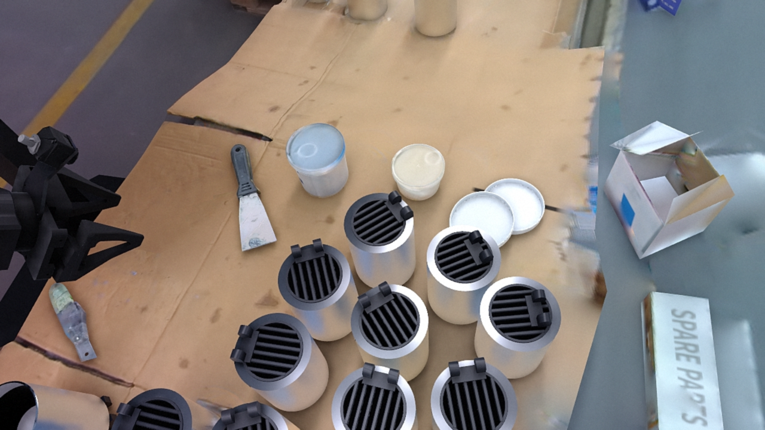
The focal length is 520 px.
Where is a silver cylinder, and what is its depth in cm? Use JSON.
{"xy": [330, 301], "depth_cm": 57.7}
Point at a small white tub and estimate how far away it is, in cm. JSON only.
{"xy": [417, 178], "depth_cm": 73.2}
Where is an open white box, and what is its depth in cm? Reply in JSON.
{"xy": [657, 166], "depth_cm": 79.7}
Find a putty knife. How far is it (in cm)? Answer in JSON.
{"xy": [259, 224], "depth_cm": 75.5}
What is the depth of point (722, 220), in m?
0.782
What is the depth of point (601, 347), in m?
0.702
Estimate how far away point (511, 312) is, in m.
0.555
